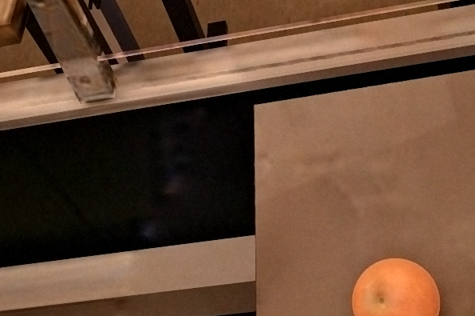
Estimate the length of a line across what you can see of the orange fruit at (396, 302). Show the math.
True span: about 7.2 cm
Endpoints: (352, 302), (439, 302)
Span in the image = 439 - 352 = 87 px
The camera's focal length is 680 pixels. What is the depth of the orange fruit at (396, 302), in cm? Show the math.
Distance from the camera = focal length * true span / span in the image = 680 * 7.2 / 87 = 56.3 cm
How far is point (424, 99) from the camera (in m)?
0.752
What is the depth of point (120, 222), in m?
1.186
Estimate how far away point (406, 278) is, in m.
0.557
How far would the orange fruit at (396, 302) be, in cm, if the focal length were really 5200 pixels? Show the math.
Distance from the camera = focal length * true span / span in the image = 5200 * 7.2 / 87 = 430.3 cm
